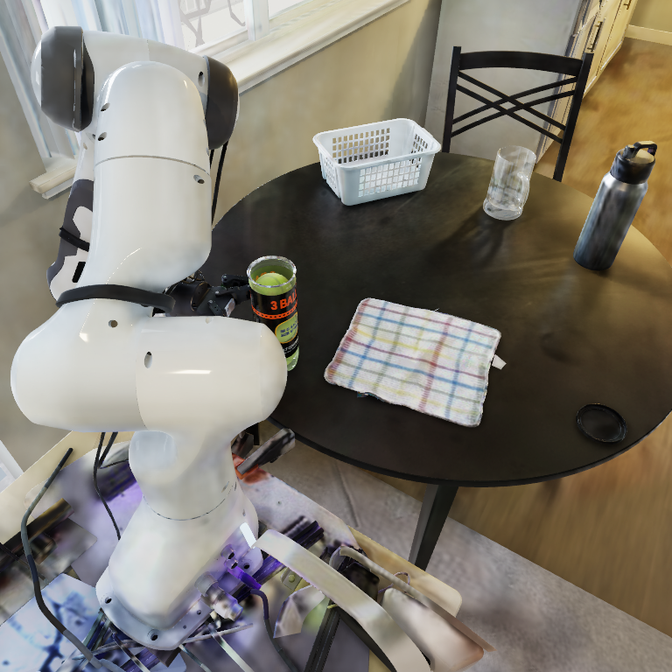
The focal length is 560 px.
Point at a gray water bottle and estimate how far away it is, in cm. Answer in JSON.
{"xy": [619, 197], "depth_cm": 111.6}
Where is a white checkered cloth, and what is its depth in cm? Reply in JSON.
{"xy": [383, 361], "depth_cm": 104.2}
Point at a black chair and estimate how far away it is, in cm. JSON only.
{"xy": [459, 58], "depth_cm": 183.6}
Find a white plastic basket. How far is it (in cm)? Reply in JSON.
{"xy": [346, 180], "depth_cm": 135.3}
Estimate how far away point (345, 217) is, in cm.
137.5
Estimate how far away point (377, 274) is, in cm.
122.5
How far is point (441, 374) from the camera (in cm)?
102.5
